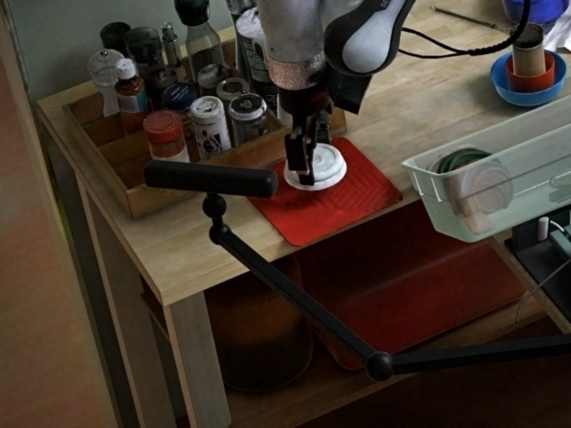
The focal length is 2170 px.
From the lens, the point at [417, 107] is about 3.31 m away.
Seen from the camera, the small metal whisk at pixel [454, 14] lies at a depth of 3.48 m.
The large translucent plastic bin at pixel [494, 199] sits 3.03 m from the camera.
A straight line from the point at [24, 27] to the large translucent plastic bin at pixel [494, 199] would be 0.83 m long.
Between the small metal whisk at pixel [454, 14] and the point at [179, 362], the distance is 0.72 m.
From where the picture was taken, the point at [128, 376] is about 3.82 m away.
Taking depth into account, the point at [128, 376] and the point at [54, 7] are 0.76 m apart.
